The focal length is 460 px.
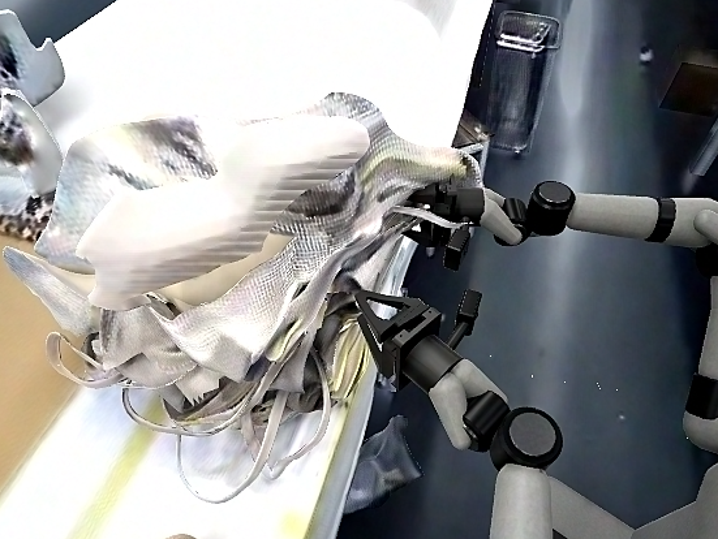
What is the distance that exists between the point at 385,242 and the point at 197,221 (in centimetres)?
26.9

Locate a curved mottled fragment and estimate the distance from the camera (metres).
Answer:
[5, 147], 1.109 metres

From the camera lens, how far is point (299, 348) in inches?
23.43

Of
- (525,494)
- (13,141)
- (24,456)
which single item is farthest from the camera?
(13,141)

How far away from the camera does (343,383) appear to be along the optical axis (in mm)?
652

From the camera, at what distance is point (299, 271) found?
0.54 meters

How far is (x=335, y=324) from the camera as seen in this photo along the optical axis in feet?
2.22

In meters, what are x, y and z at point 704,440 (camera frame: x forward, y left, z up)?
(0.594, -0.521, -0.259)

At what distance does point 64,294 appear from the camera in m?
0.58

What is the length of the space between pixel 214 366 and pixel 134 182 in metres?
0.26

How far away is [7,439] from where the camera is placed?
0.69 m

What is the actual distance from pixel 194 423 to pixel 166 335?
0.12 m

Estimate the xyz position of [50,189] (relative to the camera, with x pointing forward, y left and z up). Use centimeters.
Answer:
(104.6, 59.9, 13.7)

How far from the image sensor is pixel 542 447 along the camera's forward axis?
40.3 centimetres

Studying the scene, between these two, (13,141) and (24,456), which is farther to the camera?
(13,141)

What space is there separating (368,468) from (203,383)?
0.60 meters

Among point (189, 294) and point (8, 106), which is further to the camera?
point (8, 106)

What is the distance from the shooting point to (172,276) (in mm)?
464
